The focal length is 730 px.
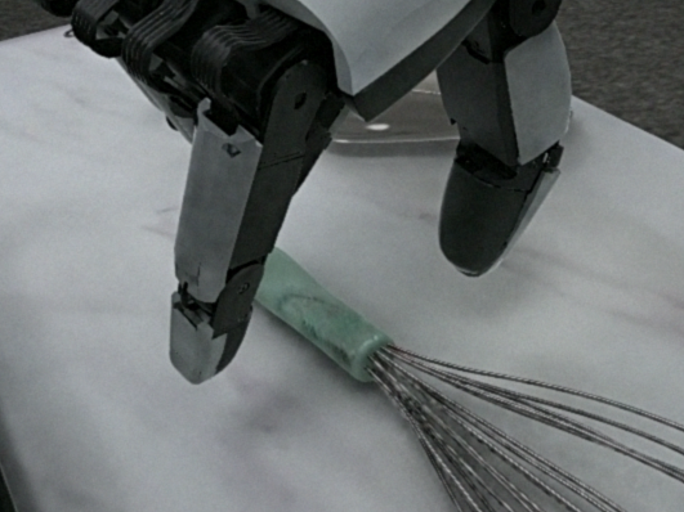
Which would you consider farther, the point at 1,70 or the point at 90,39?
the point at 1,70

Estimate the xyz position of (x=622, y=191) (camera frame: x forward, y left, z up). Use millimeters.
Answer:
(374, -142, 32)

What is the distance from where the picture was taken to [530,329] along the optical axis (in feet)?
0.969

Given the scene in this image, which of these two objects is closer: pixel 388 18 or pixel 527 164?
pixel 388 18

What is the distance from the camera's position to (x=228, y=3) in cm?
16.0

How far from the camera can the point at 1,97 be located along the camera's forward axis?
52.1 cm

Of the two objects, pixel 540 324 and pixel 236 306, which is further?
pixel 540 324

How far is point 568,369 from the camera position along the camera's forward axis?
0.906 feet

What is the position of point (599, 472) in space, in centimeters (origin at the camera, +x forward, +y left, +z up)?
(23.7, -8.6, -7.3)

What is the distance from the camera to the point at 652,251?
13.09 inches

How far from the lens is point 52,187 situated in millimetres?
414

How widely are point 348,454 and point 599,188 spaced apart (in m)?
0.210

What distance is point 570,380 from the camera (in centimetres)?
27.2

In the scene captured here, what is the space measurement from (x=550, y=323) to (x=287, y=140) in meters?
0.176

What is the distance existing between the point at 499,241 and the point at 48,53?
18.15 inches

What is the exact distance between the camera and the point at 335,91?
16.6cm

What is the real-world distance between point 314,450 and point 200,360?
7.2cm
